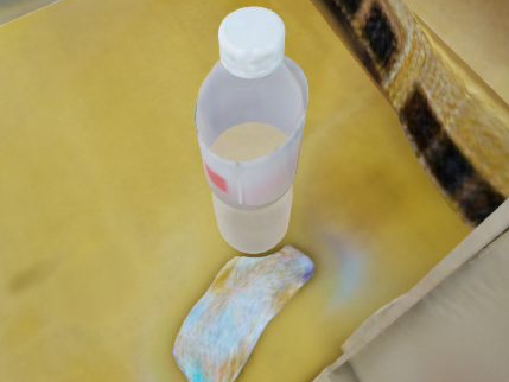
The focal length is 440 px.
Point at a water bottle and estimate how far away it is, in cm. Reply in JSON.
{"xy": [259, 128], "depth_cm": 22.9}
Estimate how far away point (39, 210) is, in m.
0.434
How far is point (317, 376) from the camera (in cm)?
33.4
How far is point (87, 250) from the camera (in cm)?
40.9
